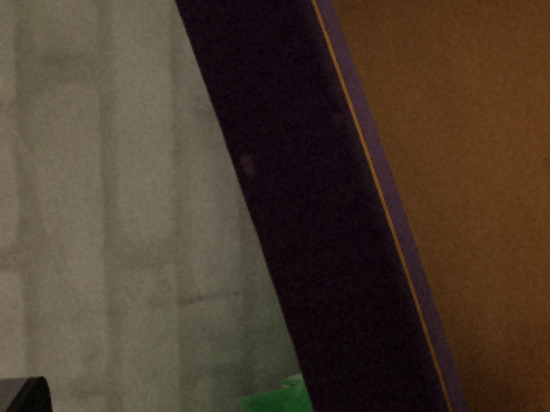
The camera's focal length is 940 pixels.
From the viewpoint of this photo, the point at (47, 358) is 543 millimetres away.
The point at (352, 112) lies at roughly 200 millimetres from the camera.
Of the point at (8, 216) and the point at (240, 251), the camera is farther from the point at (240, 251).
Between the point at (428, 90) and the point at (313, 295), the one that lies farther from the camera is the point at (428, 90).
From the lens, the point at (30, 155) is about 534 millimetres away.
